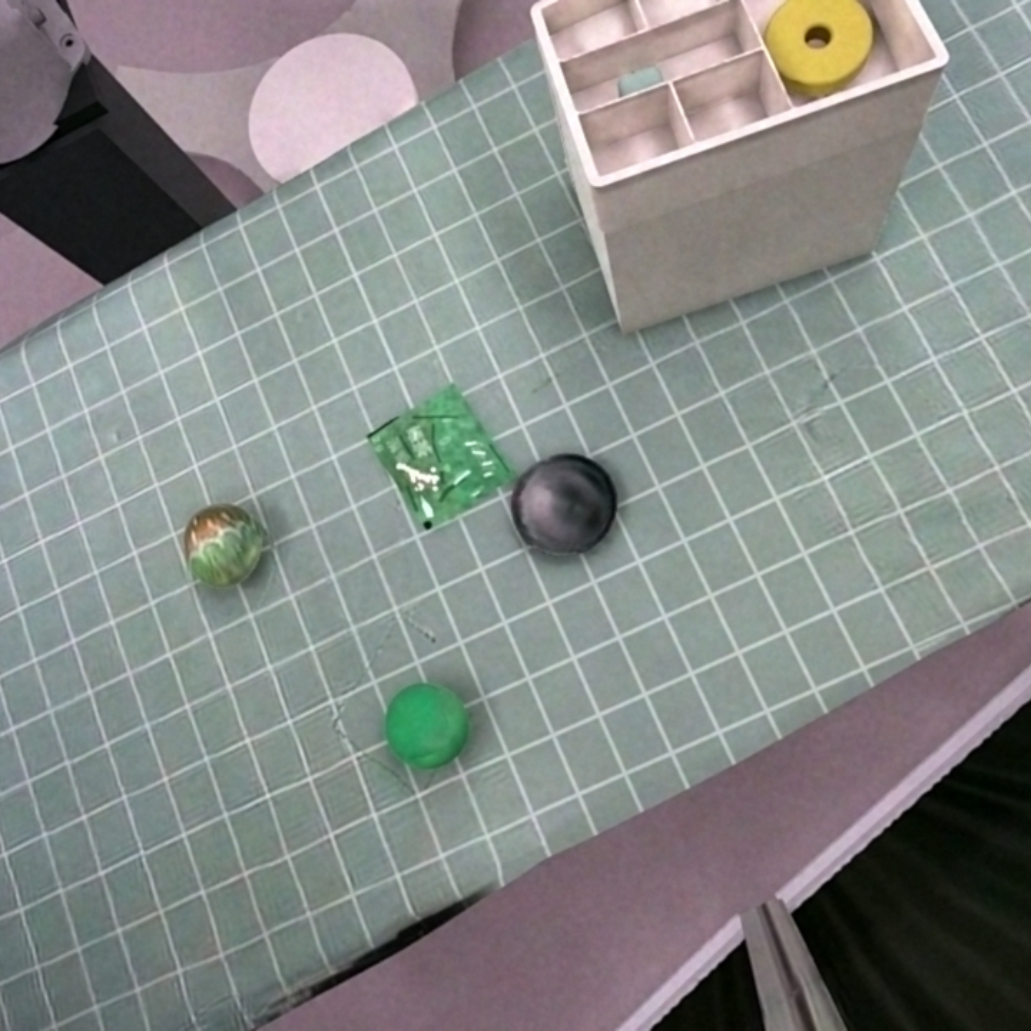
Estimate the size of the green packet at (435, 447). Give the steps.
True span ≈ 9.9 cm
Endpoints: (411, 408), (471, 503)
Span in the image = √((471 - 411)² + (503 - 408)²) = 112 px
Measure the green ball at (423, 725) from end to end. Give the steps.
True span ≈ 6.4 cm
Endpoints: (383, 725), (469, 725)
Span in the image = 469 - 383 = 86 px
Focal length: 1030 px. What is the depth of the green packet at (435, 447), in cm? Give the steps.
Distance = focal length · true span / span in the image = 1030 · 9.9 / 112 = 91.0 cm
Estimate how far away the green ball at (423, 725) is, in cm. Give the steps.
Distance = focal length · true span / span in the image = 1030 · 6.4 / 86 = 76.7 cm
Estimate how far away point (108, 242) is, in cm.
114.5
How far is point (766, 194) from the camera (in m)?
0.675
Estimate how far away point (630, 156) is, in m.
0.666
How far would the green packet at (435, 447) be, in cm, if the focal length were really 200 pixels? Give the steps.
Distance = focal length · true span / span in the image = 200 · 9.9 / 112 = 17.7 cm
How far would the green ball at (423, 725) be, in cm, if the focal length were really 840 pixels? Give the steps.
Distance = focal length · true span / span in the image = 840 · 6.4 / 86 = 62.5 cm
